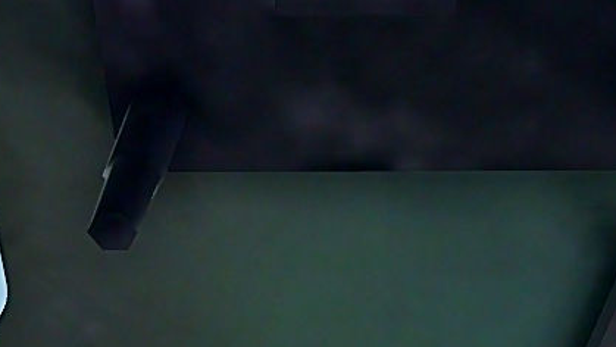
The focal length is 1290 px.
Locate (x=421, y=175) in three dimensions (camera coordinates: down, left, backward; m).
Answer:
(0.000, -0.009, -0.099)

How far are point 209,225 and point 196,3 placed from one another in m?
0.021

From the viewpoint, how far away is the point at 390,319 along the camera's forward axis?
0.107 meters

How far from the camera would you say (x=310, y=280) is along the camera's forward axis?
0.345 feet

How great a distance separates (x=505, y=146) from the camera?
0.305ft

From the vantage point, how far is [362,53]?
0.090 metres

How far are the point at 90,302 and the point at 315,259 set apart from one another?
2.0 centimetres

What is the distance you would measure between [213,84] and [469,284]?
2.8cm

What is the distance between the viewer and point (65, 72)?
0.097 metres

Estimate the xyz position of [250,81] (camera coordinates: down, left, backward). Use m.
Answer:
(-0.007, 0.004, -0.092)

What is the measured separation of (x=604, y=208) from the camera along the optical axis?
9.9 cm

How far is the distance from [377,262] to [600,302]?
18mm

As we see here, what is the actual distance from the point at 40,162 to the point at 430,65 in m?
0.032

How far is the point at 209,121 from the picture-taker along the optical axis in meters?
0.094

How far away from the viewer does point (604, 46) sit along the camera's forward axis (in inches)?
3.46

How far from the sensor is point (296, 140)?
9.4 centimetres

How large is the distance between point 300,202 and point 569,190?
0.021 meters

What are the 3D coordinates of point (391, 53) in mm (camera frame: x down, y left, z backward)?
(-8, -6, -90)
